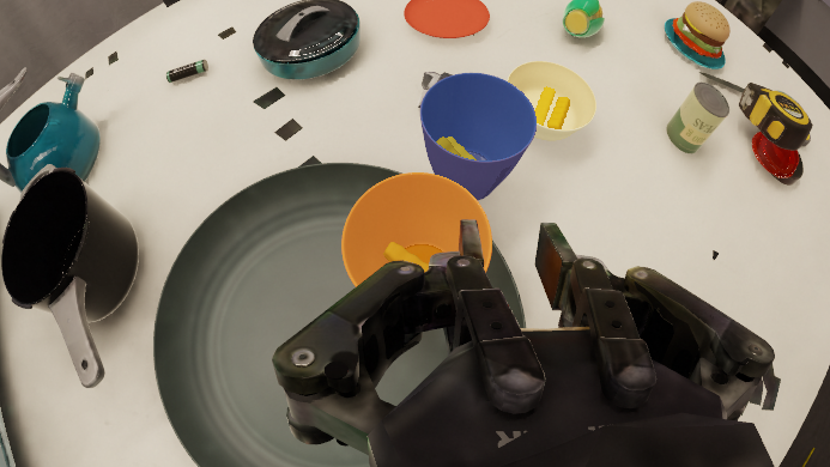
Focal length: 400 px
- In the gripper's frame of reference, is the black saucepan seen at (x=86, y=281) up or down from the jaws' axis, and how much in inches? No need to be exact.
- Down 2 inches
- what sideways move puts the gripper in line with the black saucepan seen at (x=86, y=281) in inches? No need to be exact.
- Left 11 inches
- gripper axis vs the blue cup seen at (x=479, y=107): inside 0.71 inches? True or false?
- False
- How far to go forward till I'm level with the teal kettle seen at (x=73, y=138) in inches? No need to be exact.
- 5 inches
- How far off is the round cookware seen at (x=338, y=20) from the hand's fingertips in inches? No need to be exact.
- 12 inches
